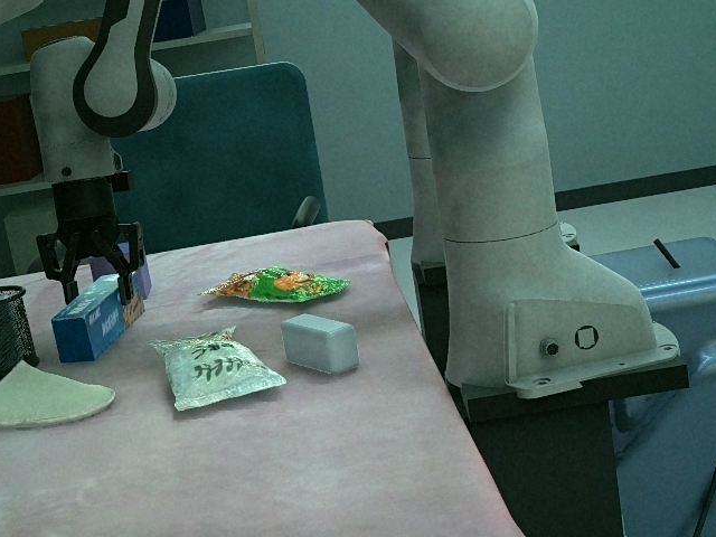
Operator: Of the blue box at column 100, row 323 and the white slipper at column 45, row 404, which lies nearer to the camera?
Robot: The white slipper.
Operator: does the spot at column 302, row 197 sit closer to the lens than the white snack bag at column 220, row 366 does
(yes/no)
Robot: No.
Operator: Give an estimate of the distance between the spot at column 177, row 182 and the white snack bag at column 220, row 366.
Robot: 4.6 feet.
Operator: distance camera the spot at column 177, row 182
Robot: 8.9 feet.
Operator: Give the 3D distance separating the blue box at column 100, row 323 and the spot at column 207, row 253.
Robot: 1.6 feet.
Operator: Is the spot at column 102, row 471 or the spot at column 207, row 253 the nearer one?
Robot: The spot at column 102, row 471.
